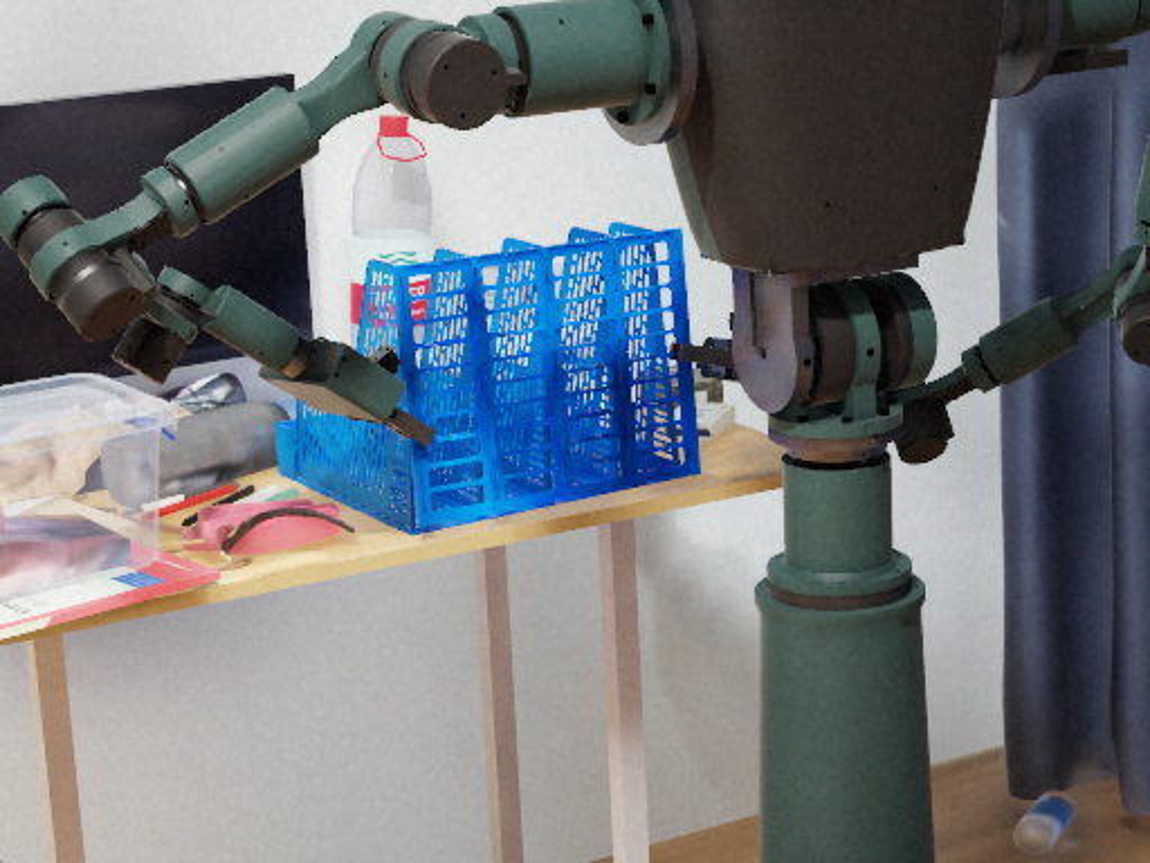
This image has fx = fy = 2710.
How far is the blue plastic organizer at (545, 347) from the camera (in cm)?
271.0
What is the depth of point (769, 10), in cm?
226.8
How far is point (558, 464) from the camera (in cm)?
269.9
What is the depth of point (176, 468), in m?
2.809
